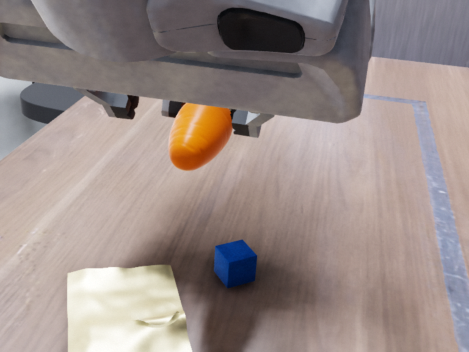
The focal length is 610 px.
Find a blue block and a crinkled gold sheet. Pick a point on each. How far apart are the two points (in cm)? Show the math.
Blue block: pixel (233, 263), depth ≈ 46.6 cm
Crinkled gold sheet: pixel (159, 311), depth ≈ 44.0 cm
Offset across the image ≈ 6.2 cm
Depth offset = 46.6 - 44.0 = 2.6 cm
Total distance = √(offset across the image² + depth offset²) = √(6.2² + 2.6²) = 6.7 cm
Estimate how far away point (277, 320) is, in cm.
44.6
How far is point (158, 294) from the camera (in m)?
0.462
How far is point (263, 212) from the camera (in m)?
0.582
